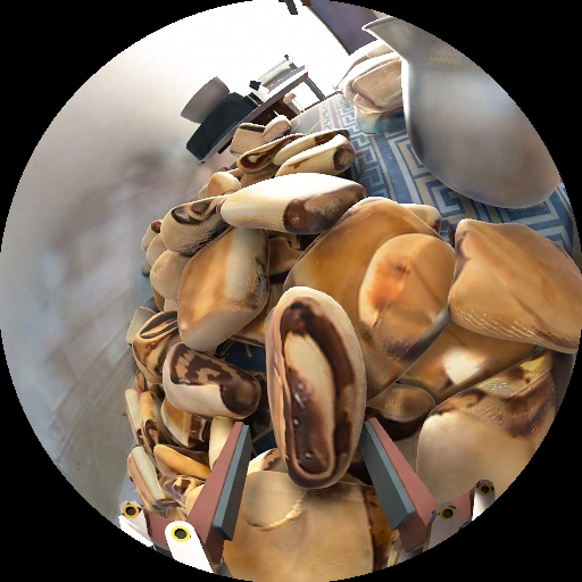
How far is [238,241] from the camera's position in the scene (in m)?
0.169

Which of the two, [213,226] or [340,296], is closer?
[340,296]

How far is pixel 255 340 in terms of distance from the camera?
0.189 metres

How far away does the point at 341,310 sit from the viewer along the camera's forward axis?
85 mm

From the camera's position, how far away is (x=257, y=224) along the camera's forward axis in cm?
14.8

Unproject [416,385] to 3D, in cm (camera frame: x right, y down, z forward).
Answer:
(8.4, 6.4, 10.7)

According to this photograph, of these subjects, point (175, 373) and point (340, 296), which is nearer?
point (340, 296)

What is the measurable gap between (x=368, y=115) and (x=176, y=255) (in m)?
0.336

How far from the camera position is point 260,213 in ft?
0.442

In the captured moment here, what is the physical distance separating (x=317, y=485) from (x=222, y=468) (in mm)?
46

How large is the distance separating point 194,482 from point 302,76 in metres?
0.770

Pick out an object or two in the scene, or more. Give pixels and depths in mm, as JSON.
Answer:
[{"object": "golden pastry", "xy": [491, 288], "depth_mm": 56}, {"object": "rolled pastry", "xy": [283, 199], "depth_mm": 128}]

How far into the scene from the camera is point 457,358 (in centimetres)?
9.1

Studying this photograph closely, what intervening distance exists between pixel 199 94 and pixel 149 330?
702 mm

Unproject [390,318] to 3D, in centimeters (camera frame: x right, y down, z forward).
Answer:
(5.1, 1.4, 9.4)

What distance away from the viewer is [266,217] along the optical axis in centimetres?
13.4

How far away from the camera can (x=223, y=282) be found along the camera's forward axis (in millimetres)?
155

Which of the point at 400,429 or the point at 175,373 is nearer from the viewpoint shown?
the point at 400,429
